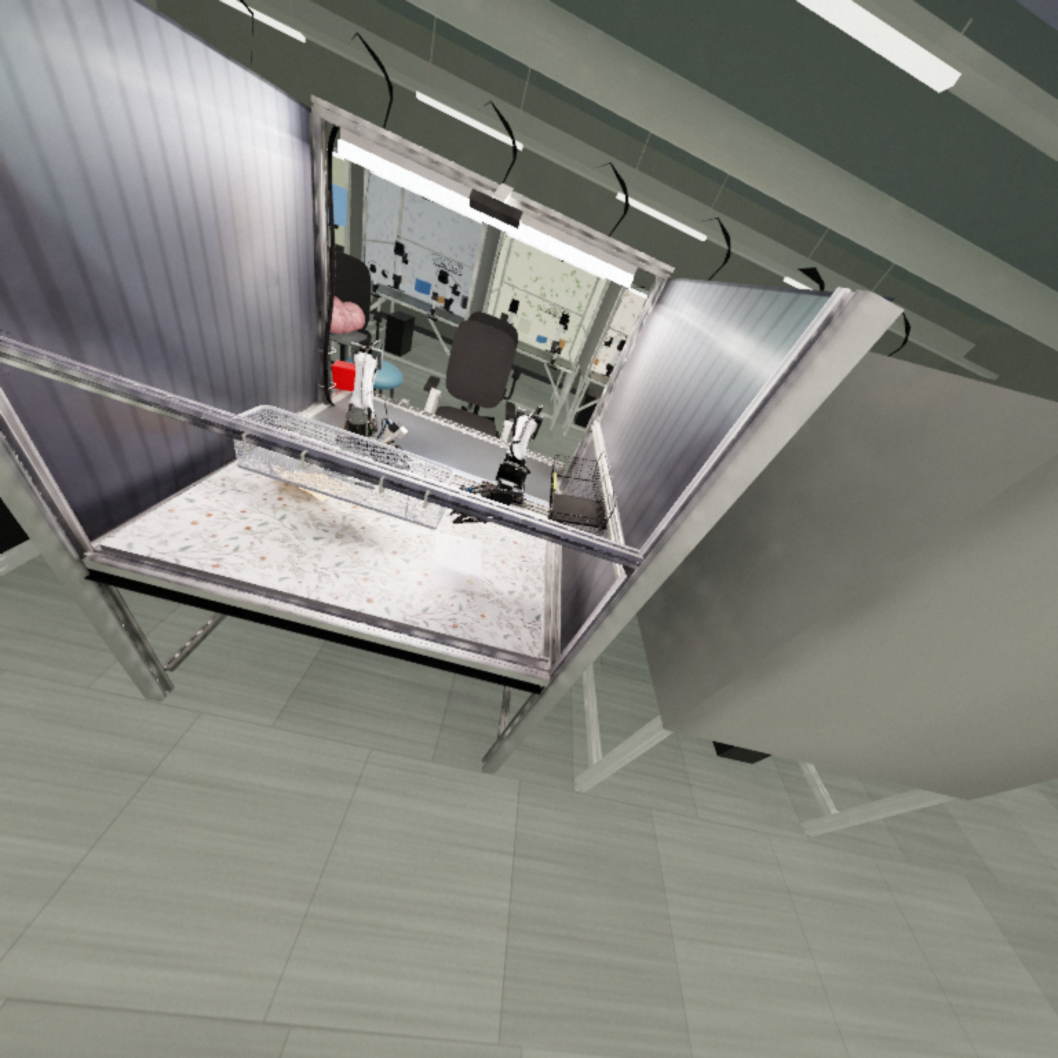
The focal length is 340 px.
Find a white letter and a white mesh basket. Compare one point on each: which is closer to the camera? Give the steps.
White letter: at (466, 557), depth: about 116.6 cm
White mesh basket: at (369, 506), depth: about 68.3 cm
Depths: 68.3 < 116.6
Closer to the camera: white mesh basket
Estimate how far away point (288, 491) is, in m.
1.122
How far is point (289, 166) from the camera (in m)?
1.024
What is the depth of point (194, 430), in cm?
100.6
